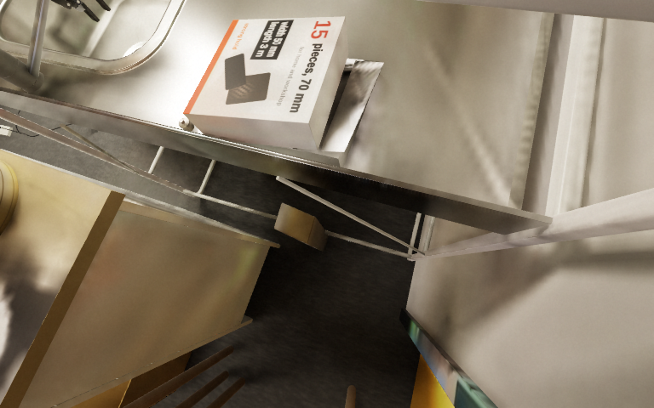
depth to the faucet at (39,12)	41 centimetres
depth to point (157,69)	47 centimetres
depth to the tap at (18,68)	46 centimetres
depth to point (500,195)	34 centimetres
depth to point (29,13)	61 centimetres
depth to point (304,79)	30 centimetres
